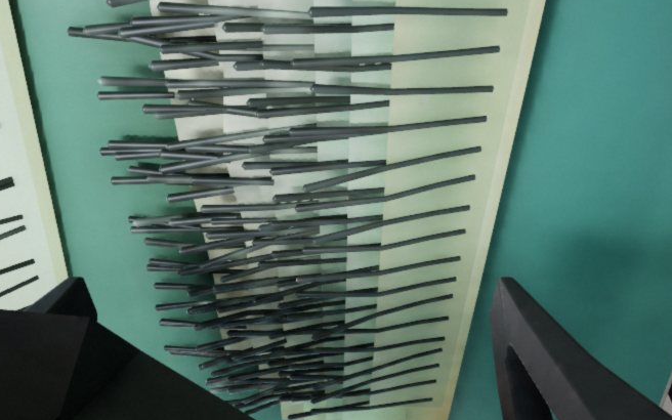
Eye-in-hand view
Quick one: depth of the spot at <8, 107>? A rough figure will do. 14 centimetres
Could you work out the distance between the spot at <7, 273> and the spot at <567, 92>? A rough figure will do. 15 centimetres
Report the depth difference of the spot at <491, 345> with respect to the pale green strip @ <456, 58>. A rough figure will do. 8 centimetres
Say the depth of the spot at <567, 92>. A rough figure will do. 14 centimetres
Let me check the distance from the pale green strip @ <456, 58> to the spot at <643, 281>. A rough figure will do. 10 centimetres
